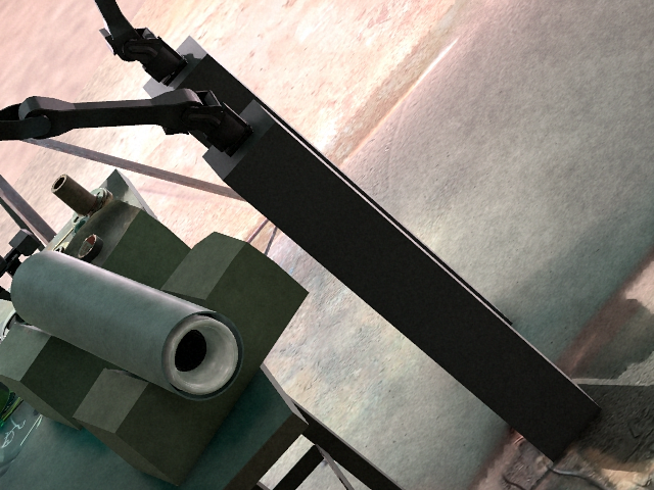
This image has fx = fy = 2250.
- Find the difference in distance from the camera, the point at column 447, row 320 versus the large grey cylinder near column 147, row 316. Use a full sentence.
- In this image, the point at column 447, row 320 is behind the large grey cylinder near column 147, row 316 by roughly 0.89m.
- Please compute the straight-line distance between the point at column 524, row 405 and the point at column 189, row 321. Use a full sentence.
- The distance from the point at column 524, row 405 to the point at column 189, row 321 is 1.23m.
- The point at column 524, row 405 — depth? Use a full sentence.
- Seen from the camera, the point at column 524, row 405 lies at a depth of 4.29m.
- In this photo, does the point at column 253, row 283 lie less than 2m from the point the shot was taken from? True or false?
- False
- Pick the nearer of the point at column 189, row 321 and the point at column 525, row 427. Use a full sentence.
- Of the point at column 189, row 321 and the point at column 525, row 427, the shallower in depth is the point at column 189, row 321.
